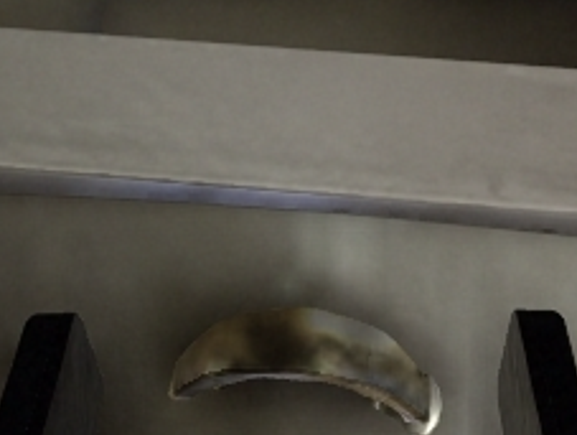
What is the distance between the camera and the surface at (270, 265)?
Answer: Approx. 6 inches
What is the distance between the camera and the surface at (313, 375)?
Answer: Approx. 5 inches
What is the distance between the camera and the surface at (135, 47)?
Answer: Approx. 7 inches
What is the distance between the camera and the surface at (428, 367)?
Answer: Approx. 6 inches
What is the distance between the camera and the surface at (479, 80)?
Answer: Approx. 7 inches
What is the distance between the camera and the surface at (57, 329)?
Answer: Approx. 5 inches
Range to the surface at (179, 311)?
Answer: Approx. 6 inches
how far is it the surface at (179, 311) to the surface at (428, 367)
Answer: Approx. 2 inches
